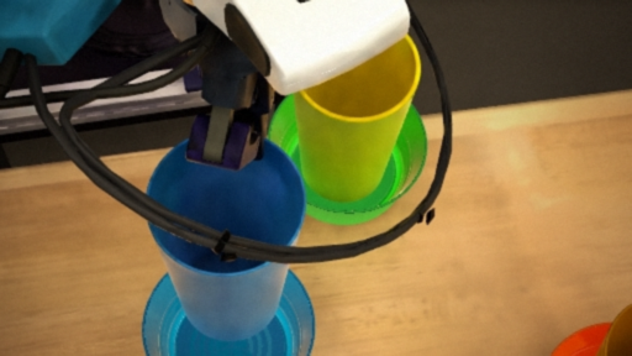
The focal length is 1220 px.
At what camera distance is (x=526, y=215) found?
0.95m

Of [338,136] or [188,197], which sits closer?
[188,197]

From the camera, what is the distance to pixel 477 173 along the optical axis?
37.81 inches

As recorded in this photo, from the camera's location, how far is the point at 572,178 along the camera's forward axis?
3.156ft

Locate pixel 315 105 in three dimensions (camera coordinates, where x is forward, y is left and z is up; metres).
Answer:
(0.802, 0.000, 0.048)

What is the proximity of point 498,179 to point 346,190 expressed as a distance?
128 millimetres

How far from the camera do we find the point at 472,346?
2.945 feet

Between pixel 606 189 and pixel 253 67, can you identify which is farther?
pixel 606 189

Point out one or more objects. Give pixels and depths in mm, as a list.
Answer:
- yellow-green tumbler (362, 163): 869 mm

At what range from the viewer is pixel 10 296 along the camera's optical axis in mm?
901

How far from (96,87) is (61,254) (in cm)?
42.2

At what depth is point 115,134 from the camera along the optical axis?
203.9 cm

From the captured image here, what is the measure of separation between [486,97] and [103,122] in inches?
43.73

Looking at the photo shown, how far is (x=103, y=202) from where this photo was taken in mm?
937

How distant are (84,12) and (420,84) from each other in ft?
5.28

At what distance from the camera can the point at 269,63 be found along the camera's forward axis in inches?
19.29

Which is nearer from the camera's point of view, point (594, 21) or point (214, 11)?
point (214, 11)

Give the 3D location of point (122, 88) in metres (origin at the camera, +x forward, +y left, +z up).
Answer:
(0.518, 0.082, 0.038)
